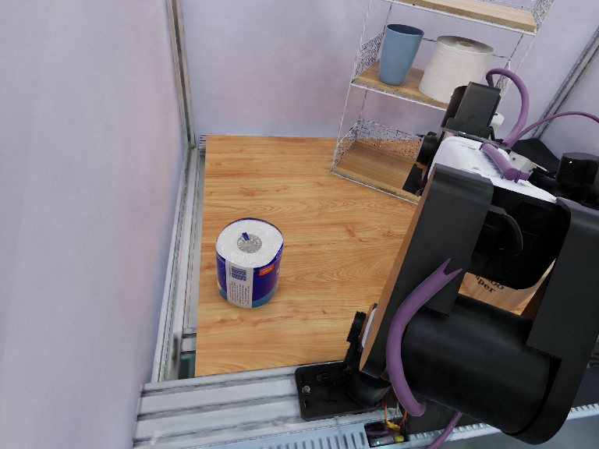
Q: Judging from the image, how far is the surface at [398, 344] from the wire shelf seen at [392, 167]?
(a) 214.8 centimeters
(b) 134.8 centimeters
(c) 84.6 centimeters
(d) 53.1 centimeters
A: c
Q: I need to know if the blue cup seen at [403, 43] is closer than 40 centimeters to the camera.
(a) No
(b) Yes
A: a
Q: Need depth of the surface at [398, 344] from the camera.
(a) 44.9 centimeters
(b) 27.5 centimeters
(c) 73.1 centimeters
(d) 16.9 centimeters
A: d
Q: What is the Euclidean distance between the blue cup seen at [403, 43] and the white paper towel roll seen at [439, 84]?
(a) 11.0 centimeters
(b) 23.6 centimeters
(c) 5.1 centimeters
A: a
